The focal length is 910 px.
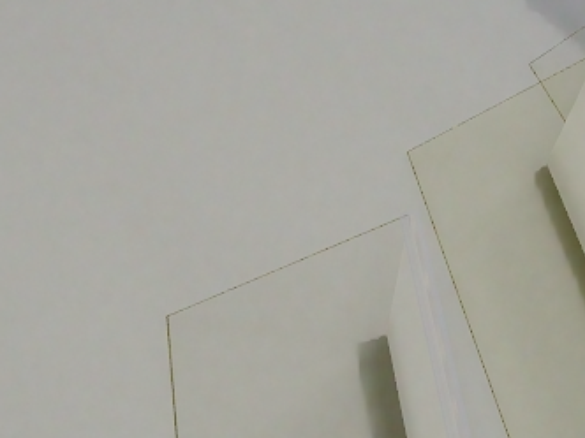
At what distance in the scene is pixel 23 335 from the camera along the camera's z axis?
0.143m

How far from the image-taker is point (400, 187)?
0.642ft

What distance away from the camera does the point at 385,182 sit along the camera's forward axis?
19.4 cm

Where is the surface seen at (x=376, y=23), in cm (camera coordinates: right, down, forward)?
(2.1, -4.7, 22.2)

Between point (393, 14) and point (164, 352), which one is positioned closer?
point (164, 352)

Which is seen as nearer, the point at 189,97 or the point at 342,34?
the point at 189,97

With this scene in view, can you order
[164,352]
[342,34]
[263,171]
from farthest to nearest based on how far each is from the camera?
[342,34] > [263,171] > [164,352]

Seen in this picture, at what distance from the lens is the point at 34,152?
162mm

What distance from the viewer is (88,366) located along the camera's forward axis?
14.4cm

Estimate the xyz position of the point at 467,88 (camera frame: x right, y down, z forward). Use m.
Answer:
(0.044, -0.032, 0.225)

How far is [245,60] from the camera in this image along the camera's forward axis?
0.196 metres

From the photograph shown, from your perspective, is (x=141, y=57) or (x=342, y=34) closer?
(x=141, y=57)

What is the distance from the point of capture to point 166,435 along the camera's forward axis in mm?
143

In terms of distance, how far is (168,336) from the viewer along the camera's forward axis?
0.152 m

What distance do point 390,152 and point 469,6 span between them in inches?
2.62

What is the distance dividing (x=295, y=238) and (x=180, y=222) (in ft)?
0.074

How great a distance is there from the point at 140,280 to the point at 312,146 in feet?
0.171

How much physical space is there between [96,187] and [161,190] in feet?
0.038

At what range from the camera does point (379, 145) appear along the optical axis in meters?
0.200

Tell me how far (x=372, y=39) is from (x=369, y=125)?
28 mm

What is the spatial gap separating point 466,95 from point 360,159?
1.71 inches

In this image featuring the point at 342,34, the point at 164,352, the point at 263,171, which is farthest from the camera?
the point at 342,34

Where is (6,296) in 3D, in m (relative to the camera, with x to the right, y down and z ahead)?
(-0.044, 0.012, 0.145)
